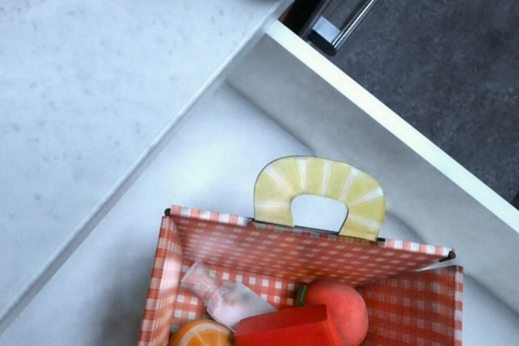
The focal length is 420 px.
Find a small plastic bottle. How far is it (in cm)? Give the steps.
Pixel: (207, 287)
Endpoints: (212, 317), (239, 281)
Apparent size = √((239 − 212)² + (317 − 281)²) = 45 px
Real size ≈ 3.2 cm
Depth = focal length × real size / apparent size = 420 × 3.2 / 45 = 29.9 cm
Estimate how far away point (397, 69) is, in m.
1.249
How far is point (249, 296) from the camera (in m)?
0.296
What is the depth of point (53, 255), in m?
0.159
